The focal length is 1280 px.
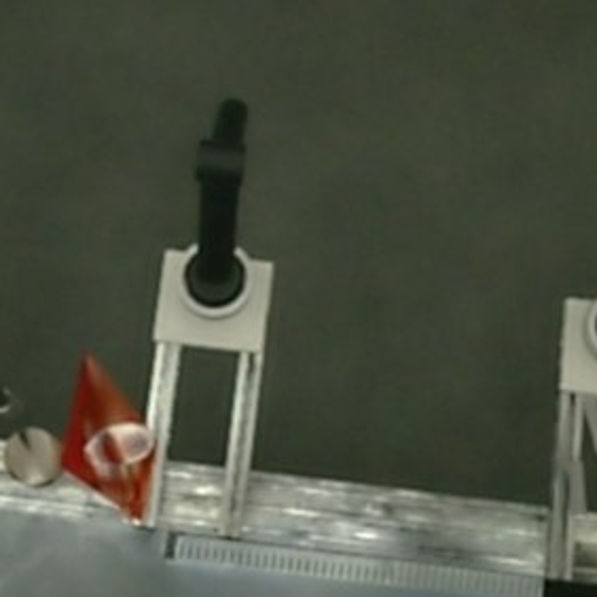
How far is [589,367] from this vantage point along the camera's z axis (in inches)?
67.23

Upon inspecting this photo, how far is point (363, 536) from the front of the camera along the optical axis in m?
1.689

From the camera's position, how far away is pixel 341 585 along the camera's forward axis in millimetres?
1672

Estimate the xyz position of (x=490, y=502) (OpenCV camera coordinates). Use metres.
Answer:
(0.252, 0.270, 1.706)

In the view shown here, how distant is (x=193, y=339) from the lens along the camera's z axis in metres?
1.695

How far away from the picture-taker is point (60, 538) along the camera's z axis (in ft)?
5.479

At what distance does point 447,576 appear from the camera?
1681 millimetres

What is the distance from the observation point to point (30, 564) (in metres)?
1.661

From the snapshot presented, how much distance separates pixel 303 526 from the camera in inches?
66.51

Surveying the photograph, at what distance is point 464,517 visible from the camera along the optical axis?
1700mm
